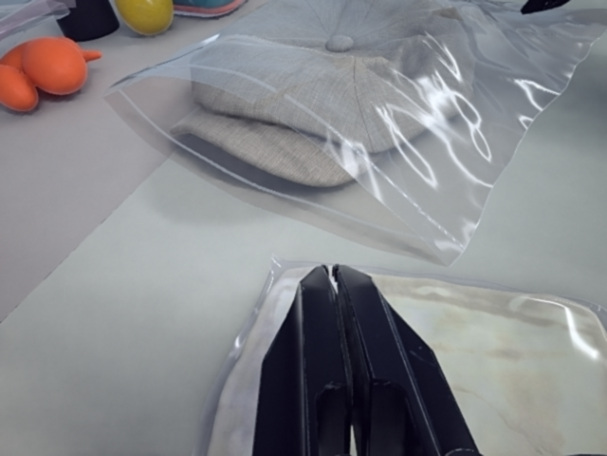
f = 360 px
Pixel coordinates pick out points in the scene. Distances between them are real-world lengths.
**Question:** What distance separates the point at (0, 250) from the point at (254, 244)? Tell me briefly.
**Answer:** Just about 15.7 centimetres.

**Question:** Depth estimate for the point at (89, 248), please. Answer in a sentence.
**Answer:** I'd estimate 21.1 centimetres.

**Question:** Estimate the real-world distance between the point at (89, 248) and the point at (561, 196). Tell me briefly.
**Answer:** Just about 27.3 centimetres.

